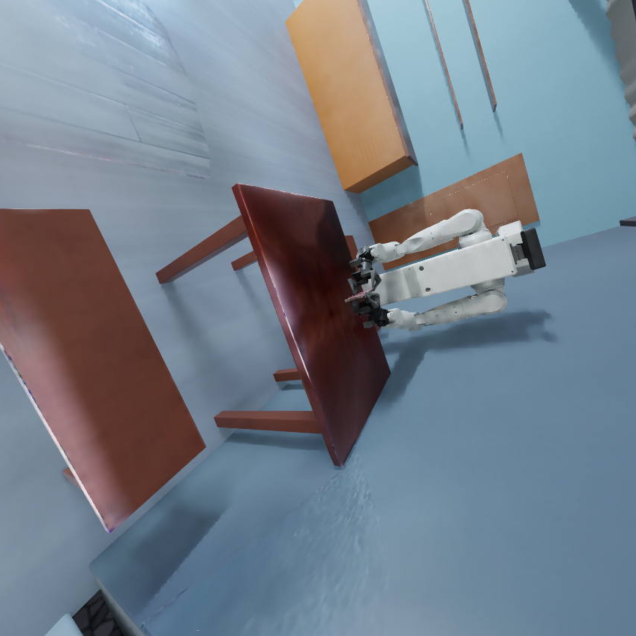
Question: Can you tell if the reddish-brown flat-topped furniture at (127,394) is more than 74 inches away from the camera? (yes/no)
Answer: no

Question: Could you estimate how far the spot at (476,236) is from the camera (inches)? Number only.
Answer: 45.3

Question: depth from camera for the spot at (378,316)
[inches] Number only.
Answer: 43.5

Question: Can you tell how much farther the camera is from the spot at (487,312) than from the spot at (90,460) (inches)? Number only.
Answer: 22.0

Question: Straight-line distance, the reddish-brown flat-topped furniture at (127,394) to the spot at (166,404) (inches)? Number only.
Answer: 4.4

